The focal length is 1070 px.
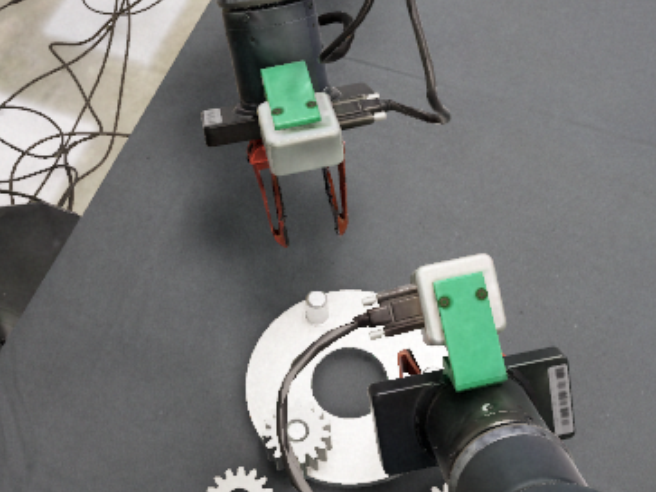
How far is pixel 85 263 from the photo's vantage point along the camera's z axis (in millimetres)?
765

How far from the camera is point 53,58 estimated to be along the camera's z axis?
203.2cm

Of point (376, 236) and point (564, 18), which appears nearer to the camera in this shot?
point (376, 236)

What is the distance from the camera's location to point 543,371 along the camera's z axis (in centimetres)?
57.1

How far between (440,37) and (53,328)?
0.38 meters

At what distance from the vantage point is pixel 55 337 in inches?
28.97

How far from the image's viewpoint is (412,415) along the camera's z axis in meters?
0.57

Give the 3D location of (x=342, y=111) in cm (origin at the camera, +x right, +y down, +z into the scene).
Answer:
(0.8, -7.6, 60.6)

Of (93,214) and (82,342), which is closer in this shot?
(82,342)

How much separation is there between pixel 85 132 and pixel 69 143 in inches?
2.99

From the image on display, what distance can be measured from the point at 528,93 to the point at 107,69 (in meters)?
1.33

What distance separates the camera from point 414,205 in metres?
0.78

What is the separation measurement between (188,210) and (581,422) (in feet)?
1.03

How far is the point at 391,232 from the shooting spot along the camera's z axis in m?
0.77

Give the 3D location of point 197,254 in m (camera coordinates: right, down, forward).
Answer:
(-0.093, 0.006, 0.765)

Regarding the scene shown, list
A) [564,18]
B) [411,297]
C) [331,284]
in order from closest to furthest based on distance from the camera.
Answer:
[411,297], [331,284], [564,18]

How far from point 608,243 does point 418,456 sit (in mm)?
259

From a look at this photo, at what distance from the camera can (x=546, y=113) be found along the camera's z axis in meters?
0.81

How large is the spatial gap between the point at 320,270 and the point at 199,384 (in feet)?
0.39

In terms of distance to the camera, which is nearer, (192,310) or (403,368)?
(403,368)

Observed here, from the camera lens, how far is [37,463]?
0.69 m

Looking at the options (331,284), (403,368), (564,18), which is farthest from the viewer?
(564,18)

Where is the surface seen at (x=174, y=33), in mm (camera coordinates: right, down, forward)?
(-294, -406, 2052)
